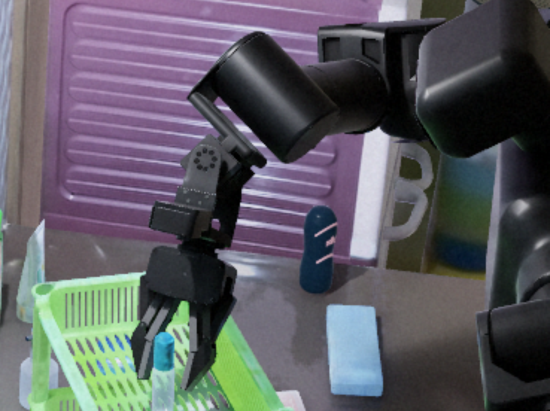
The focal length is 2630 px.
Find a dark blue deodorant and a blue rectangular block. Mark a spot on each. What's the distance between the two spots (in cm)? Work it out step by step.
Dark blue deodorant: at (316, 230), depth: about 309.3 cm
Blue rectangular block: at (361, 355), depth: about 300.5 cm
Offset in the image plane: about 15.3 cm
Depth offset = 309.3 - 300.5 = 8.8 cm
Distance = sqrt(offset in the image plane^2 + depth offset^2) = sqrt(15.3^2 + 8.8^2) = 17.7 cm
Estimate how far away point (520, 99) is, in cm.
221.7
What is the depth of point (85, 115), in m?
3.230
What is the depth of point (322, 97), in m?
2.583
